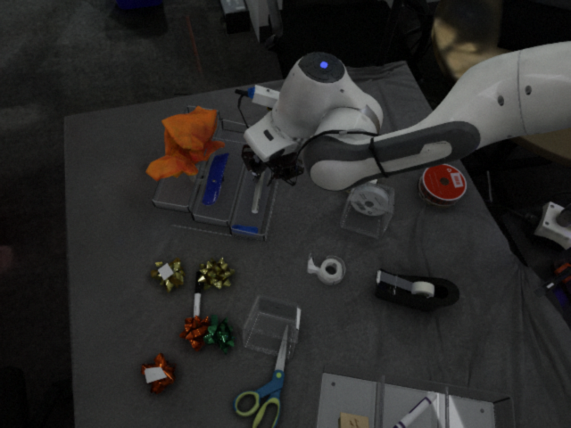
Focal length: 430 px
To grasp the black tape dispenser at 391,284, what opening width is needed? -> 3 inches
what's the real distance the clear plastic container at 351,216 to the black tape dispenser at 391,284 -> 7 inches
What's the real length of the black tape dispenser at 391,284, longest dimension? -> 6 inches
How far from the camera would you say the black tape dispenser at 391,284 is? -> 33 inches
